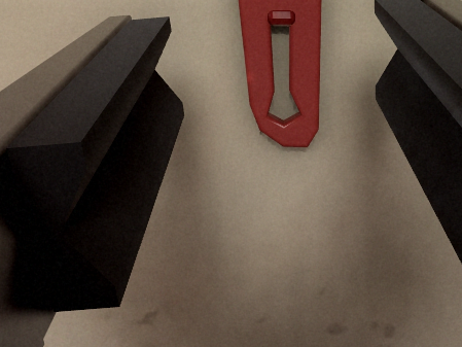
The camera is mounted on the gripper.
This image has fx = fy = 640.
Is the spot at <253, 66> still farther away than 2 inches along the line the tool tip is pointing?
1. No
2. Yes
1
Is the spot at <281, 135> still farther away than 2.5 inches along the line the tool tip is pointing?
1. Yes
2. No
2
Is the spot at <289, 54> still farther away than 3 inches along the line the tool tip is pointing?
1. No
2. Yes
1
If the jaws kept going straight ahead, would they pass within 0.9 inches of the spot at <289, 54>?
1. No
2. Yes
2
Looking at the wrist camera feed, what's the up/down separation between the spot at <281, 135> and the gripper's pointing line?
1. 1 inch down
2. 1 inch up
1
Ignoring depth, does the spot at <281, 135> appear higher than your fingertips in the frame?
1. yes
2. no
2
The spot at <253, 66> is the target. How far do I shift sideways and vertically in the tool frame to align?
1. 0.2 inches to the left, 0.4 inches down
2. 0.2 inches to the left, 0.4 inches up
1
